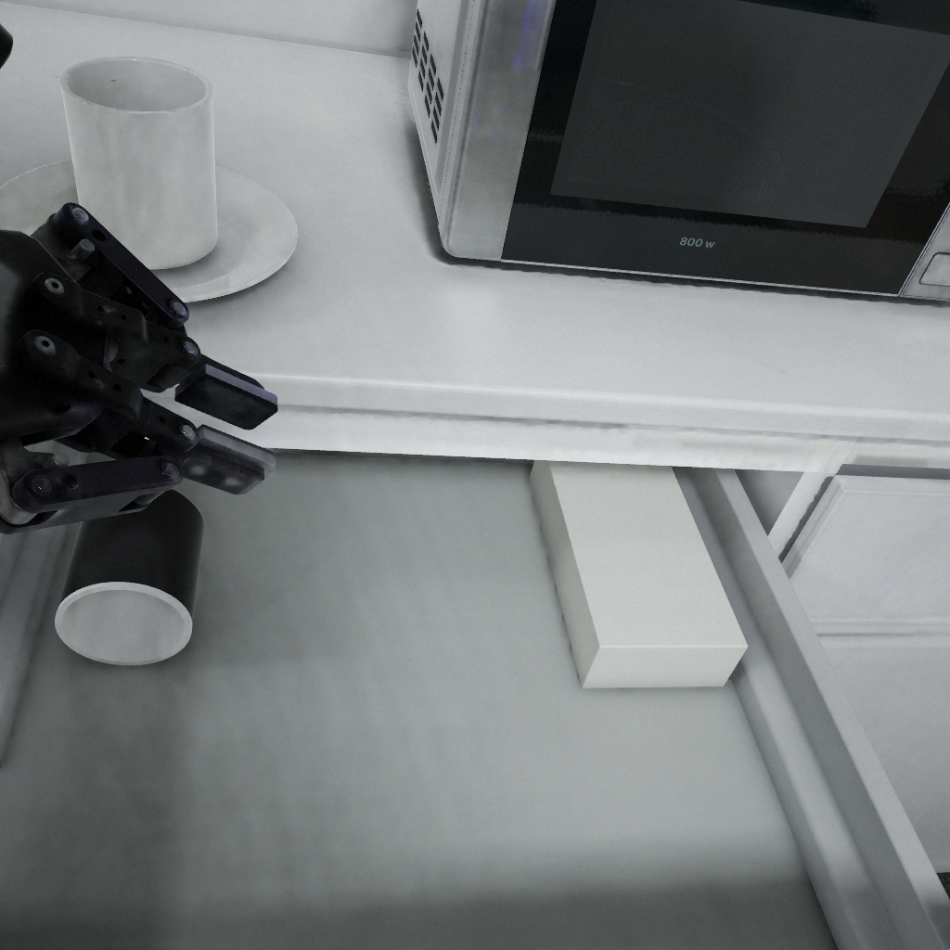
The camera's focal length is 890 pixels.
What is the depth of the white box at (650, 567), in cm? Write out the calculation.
True span ≈ 11.8 cm
Endpoints: (557, 591), (708, 553)
Apparent span = sqrt((708 - 557)^2 + (591 - 553)^2) = 156 px
Depth = focal length * true span / apparent span = 890 * 11.8 / 156 = 67.3 cm
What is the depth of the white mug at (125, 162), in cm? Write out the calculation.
True span ≈ 7.9 cm
Endpoints: (73, 164), (214, 160)
Apparent span = sqrt((214 - 73)^2 + (164 - 160)^2) = 141 px
Depth = focal length * true span / apparent span = 890 * 7.9 / 141 = 49.9 cm
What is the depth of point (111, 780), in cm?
51.5
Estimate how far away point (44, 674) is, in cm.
55.7
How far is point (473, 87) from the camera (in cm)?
53.3
